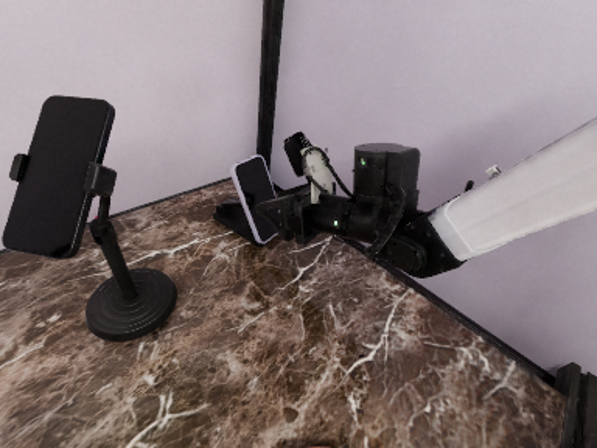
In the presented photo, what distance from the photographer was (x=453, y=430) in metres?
0.320

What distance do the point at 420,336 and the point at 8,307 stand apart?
22.83 inches

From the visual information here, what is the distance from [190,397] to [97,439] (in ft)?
0.295

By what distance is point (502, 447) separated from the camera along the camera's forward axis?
31.4cm

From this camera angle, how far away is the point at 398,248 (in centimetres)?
28.0

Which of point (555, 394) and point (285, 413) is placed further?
point (555, 394)

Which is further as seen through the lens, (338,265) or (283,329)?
(338,265)

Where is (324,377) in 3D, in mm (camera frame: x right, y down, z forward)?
(33, 197, 345)

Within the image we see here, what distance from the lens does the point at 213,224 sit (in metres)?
0.535

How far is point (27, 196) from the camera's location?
0.235 m

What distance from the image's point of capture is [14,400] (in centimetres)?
28.2

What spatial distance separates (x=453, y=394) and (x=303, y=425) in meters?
0.202

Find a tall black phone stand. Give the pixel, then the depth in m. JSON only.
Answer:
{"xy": [125, 308], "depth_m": 0.355}

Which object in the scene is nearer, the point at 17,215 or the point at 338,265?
the point at 17,215

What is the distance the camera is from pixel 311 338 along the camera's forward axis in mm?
383

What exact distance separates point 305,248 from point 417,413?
29.7 centimetres

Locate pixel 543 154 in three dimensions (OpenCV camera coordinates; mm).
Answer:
(172, -49, 191)

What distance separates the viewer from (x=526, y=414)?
1.134 ft
